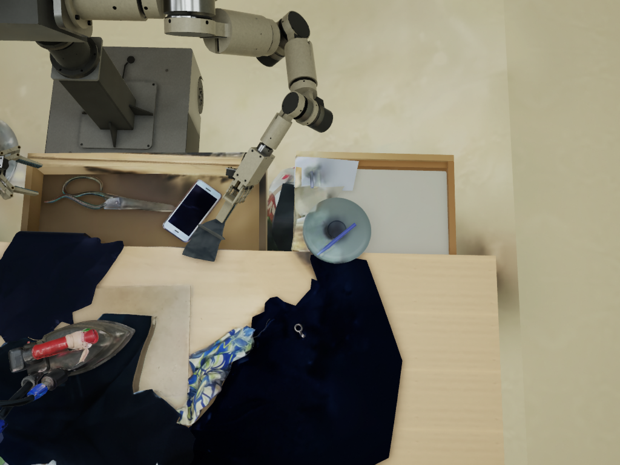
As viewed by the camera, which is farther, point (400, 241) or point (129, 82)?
point (129, 82)

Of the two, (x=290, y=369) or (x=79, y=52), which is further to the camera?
(x=79, y=52)

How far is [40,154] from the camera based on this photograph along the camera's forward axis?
1.551 metres

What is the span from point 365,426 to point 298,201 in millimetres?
572

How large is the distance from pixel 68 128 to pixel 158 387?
113.8 centimetres

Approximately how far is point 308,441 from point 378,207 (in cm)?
60.0

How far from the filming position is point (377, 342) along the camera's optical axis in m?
1.415

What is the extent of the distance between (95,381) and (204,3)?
2.910 feet

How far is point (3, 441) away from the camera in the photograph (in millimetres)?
1359

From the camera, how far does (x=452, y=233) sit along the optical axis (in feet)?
4.967

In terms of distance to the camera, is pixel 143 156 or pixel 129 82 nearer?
pixel 143 156

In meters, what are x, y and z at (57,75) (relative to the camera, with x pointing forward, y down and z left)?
(1.715, -0.451, 0.729)

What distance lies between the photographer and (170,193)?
62.92 inches

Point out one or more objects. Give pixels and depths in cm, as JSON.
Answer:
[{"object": "blue patterned cloth", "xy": [227, 350], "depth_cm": 140.0}, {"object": "grey steam iron", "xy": [59, 344], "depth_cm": 128.9}, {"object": "white paper sheet", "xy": [327, 175], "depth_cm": 154.8}, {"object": "metal scissors", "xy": [124, 204], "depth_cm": 157.7}, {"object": "dark navy fabric", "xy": [54, 271], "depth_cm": 145.5}]

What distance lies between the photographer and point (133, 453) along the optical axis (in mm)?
1343

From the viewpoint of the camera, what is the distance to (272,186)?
2089 mm

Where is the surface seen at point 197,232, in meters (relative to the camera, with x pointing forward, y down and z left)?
(1.476, -0.001, 0.279)

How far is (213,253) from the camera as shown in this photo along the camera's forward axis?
57.56 inches
